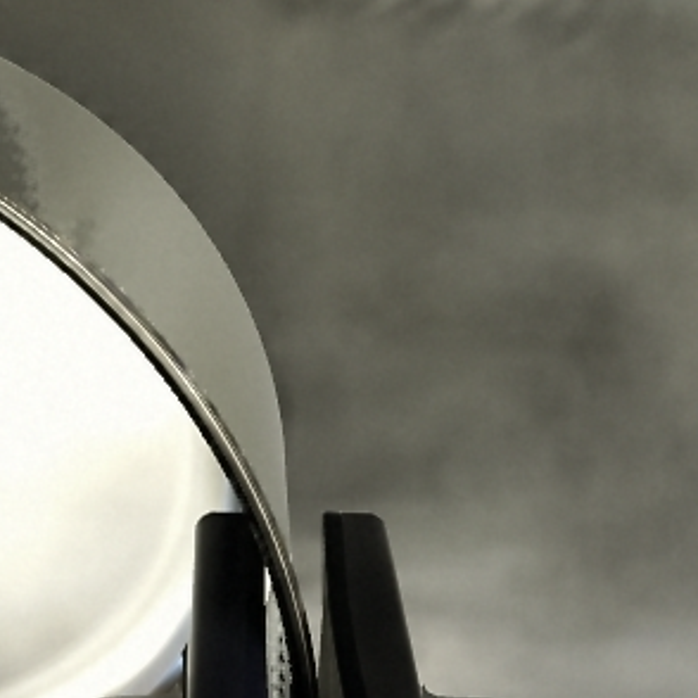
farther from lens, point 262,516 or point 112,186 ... point 112,186
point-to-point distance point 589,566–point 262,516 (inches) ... 4.5
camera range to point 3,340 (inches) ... 6.9
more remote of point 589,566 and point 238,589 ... point 589,566
